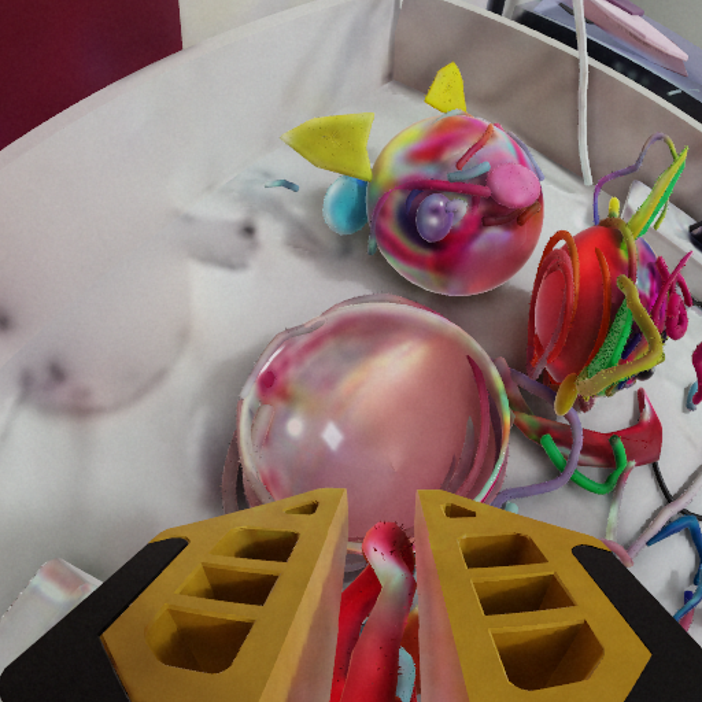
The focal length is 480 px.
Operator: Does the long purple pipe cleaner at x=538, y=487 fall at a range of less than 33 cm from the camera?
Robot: Yes
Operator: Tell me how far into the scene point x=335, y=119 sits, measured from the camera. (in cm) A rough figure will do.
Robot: 24 cm
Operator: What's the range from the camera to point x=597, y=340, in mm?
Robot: 180 mm
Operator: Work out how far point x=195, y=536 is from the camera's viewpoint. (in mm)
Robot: 66 mm
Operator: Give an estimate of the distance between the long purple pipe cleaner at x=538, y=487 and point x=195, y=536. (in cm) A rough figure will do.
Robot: 18 cm
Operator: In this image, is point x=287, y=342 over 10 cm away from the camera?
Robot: Yes
